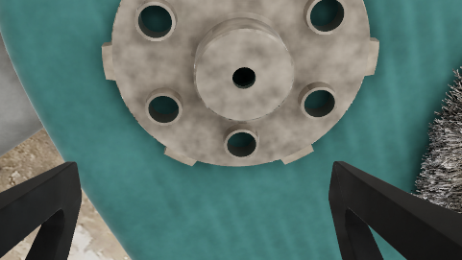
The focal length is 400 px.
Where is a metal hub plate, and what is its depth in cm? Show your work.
Pixel: (280, 2)
Opposite edges: (103, 43), (379, 43)
Apparent span = 379 - 103 = 276 px
Physical span ~ 12.7 cm
Distance from the camera = focal length * physical span / apparent span = 400 * 12.7 / 276 = 18.4 cm
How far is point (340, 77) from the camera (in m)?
0.193
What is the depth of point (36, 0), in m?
0.182
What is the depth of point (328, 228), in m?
0.242
